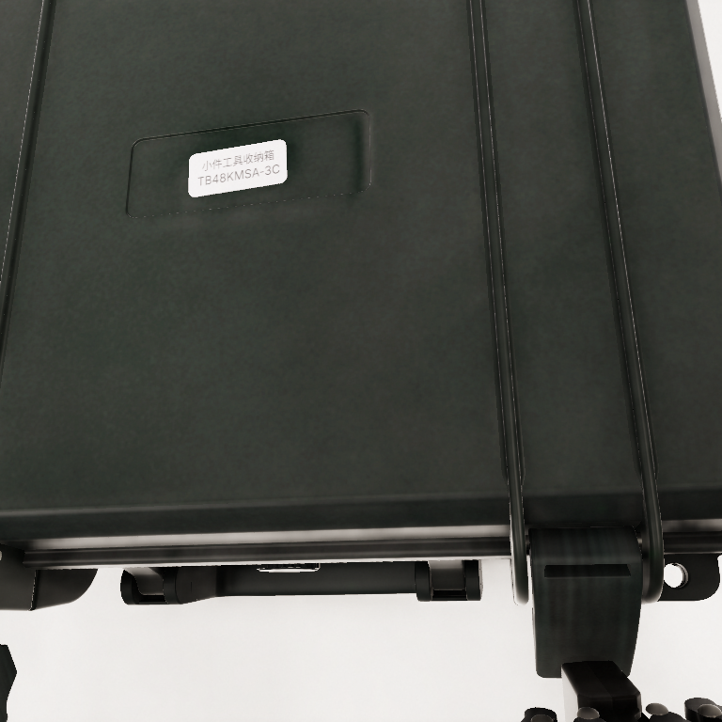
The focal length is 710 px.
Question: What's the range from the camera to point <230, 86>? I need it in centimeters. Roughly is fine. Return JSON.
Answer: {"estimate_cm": 22}

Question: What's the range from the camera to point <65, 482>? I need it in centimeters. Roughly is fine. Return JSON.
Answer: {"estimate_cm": 19}

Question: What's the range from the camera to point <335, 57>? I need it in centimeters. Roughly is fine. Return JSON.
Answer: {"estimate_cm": 21}

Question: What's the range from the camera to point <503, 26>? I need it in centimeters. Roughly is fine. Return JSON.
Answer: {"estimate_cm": 20}

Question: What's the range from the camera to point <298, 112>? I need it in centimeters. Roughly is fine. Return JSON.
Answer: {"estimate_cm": 21}

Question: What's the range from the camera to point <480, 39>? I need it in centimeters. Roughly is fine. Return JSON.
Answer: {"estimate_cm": 20}

